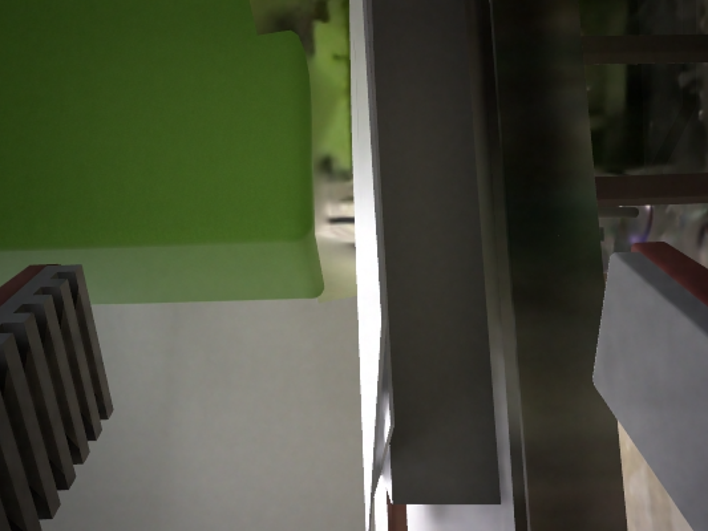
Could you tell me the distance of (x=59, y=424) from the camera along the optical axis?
0.206 ft

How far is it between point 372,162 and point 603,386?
0.053 meters

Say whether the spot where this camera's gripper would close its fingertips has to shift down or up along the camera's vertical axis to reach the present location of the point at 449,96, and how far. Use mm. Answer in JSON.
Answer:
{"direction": "up", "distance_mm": 56}

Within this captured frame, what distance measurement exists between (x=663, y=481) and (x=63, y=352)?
0.205ft

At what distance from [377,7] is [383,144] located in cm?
4.3

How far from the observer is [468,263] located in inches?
6.45

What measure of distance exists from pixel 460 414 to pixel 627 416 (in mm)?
90

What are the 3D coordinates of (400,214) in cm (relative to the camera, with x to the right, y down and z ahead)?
(1.3, -1.4, 16.7)

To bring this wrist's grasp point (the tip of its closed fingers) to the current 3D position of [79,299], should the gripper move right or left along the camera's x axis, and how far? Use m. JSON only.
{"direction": "left", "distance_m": 0.031}

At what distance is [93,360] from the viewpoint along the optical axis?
72 mm

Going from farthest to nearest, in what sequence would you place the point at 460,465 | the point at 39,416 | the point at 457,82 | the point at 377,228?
the point at 457,82, the point at 460,465, the point at 377,228, the point at 39,416

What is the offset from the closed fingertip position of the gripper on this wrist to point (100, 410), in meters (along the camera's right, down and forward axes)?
(-0.031, 0.010, 0.000)

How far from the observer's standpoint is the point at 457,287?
16.3 centimetres

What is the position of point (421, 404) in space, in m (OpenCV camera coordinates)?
(0.017, 0.035, 0.157)

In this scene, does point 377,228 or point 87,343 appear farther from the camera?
point 377,228

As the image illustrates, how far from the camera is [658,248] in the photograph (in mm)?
69

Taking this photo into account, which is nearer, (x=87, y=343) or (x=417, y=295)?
(x=87, y=343)

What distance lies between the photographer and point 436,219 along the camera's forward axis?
16.6 centimetres

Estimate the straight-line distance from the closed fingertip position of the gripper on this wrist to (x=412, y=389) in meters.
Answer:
0.088

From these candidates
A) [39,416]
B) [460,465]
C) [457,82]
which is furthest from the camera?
[457,82]

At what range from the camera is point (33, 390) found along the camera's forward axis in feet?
0.193

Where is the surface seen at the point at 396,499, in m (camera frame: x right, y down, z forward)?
(0.011, 0.058, 0.152)

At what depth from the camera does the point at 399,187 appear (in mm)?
168

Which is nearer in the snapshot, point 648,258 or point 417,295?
point 648,258

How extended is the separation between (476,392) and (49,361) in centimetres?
11.6

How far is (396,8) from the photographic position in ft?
0.588
